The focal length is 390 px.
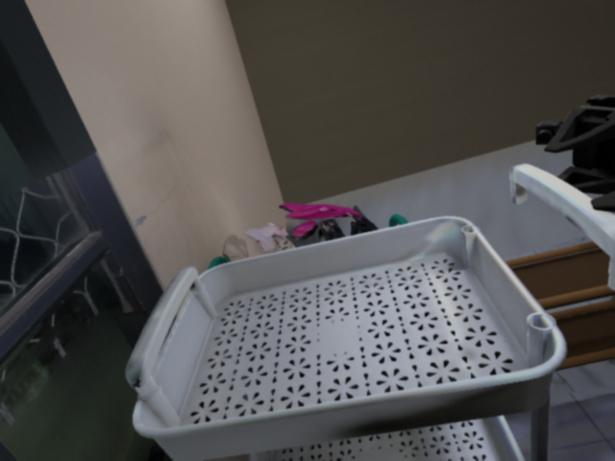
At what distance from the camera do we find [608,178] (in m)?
0.427

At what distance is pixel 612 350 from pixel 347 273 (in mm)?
954

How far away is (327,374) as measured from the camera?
1.347 ft

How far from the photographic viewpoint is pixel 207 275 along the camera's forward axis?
1.837 feet

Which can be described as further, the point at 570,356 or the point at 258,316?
the point at 570,356

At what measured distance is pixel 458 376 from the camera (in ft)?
1.209

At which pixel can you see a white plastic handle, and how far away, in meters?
(560,197), 0.351 meters

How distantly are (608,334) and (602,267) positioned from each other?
0.763ft

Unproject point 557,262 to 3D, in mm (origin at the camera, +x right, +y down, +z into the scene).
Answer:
(711, 91, 1117)

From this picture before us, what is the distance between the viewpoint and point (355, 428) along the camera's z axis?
33.4cm

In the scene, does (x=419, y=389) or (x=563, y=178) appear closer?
(x=419, y=389)

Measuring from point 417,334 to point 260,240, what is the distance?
2.108ft

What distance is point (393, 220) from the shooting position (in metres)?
1.098

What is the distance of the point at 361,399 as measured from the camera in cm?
31.0

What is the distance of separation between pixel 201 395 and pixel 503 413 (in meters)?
0.298

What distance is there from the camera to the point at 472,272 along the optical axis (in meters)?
0.493

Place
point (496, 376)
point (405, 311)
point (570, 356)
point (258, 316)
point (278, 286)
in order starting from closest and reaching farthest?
point (496, 376), point (405, 311), point (258, 316), point (278, 286), point (570, 356)

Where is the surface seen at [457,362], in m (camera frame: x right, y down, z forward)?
(0.146, 0.128, 0.382)
